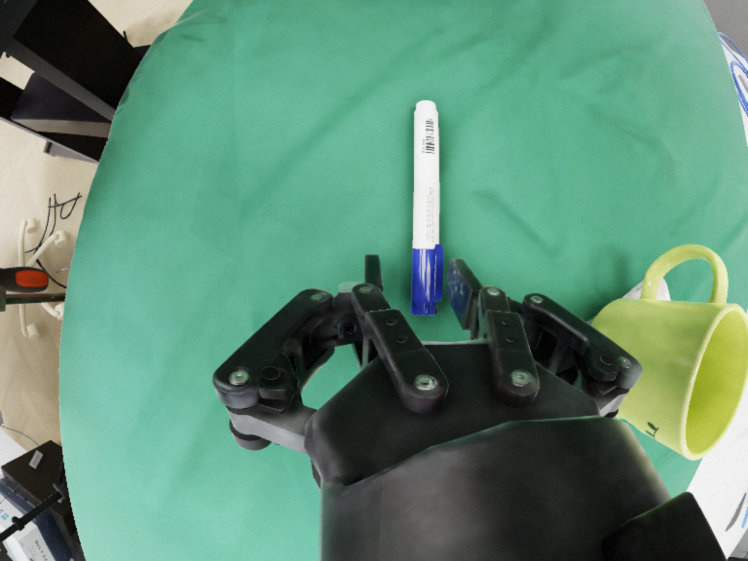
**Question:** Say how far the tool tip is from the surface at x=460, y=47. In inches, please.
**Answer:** 6.8 inches

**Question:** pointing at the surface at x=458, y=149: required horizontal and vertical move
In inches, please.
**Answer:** right 1.3 inches, up 2.5 inches

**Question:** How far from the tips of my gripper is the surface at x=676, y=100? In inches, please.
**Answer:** 14.1 inches

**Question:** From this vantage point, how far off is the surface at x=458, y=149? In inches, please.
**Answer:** 7.4 inches

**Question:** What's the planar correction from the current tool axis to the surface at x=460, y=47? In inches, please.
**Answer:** right 1.8 inches, up 5.6 inches

